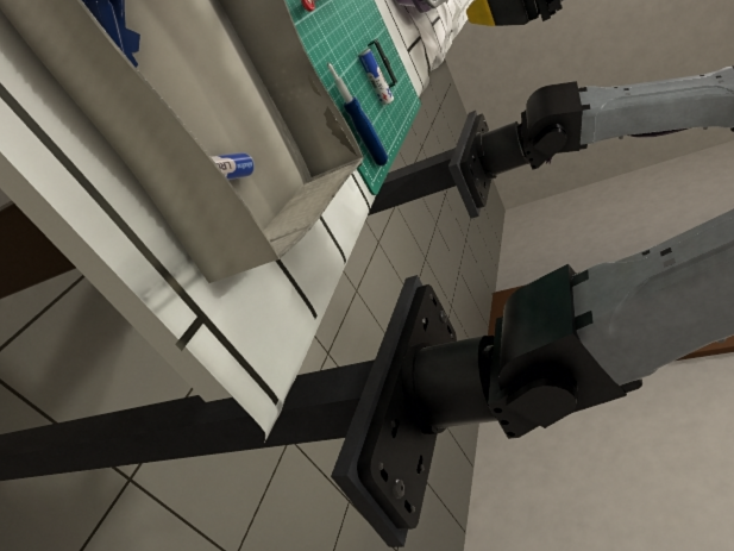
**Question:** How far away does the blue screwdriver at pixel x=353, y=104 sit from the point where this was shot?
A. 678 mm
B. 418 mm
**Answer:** B

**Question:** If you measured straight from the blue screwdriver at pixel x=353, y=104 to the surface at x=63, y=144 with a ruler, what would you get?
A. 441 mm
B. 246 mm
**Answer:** B

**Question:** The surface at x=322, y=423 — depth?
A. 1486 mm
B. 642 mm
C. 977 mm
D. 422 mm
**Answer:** D

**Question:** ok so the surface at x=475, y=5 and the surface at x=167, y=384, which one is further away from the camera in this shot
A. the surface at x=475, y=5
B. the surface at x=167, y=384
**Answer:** B

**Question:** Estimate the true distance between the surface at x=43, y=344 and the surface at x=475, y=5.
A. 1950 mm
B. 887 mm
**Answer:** B

